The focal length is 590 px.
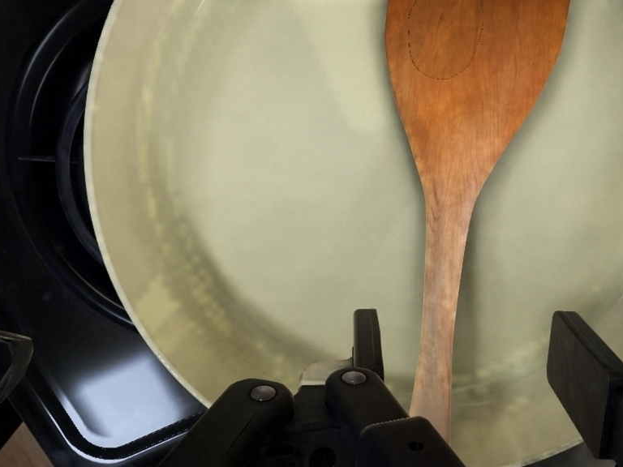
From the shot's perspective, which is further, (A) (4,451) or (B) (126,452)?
(A) (4,451)

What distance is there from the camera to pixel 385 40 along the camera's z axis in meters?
0.267

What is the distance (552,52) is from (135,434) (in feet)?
0.983

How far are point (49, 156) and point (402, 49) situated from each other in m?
0.186

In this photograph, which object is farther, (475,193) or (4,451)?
(4,451)

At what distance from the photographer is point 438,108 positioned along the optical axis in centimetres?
27.3

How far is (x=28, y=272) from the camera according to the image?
1.057 feet

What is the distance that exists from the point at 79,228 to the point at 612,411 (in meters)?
0.257

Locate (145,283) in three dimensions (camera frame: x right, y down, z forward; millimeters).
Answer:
(-76, 23, 275)

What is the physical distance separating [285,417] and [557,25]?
22.4cm

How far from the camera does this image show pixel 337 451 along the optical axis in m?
0.119

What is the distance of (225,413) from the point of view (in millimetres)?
111

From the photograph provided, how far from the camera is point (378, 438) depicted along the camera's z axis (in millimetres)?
96

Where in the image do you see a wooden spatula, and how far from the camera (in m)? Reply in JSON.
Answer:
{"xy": [531, 36], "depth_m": 0.263}

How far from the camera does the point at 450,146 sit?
27.3 centimetres

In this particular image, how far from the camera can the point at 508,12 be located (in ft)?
0.863

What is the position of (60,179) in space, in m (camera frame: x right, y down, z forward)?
(-0.124, -0.027, 0.297)

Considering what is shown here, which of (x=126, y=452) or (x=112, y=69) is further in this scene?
(x=126, y=452)
